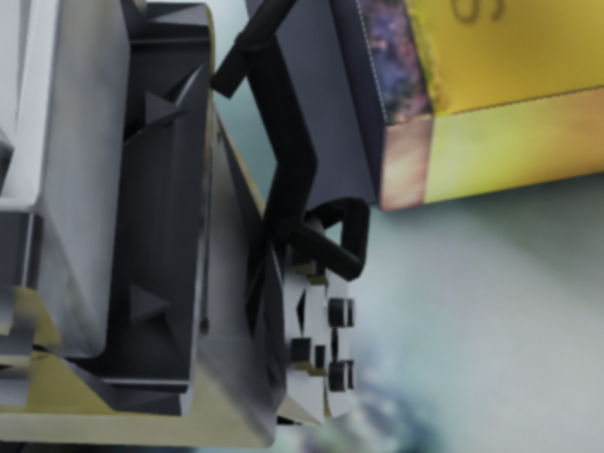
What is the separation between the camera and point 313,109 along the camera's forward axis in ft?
1.657

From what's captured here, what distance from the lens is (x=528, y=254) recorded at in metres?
0.490

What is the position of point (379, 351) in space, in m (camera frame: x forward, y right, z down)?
(0.479, 0.020, 0.033)

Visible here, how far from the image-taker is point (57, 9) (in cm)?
11.8

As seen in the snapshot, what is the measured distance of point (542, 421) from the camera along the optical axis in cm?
47.2

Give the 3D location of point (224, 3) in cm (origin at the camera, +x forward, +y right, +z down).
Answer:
(52.1, -2.3, -6.6)

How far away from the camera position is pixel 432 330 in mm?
481

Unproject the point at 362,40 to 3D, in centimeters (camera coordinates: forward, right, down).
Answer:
(45.5, 1.6, -4.8)

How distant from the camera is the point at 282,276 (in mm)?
176

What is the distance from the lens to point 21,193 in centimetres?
11.4

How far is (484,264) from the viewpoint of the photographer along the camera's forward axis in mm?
489

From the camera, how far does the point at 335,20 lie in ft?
1.673
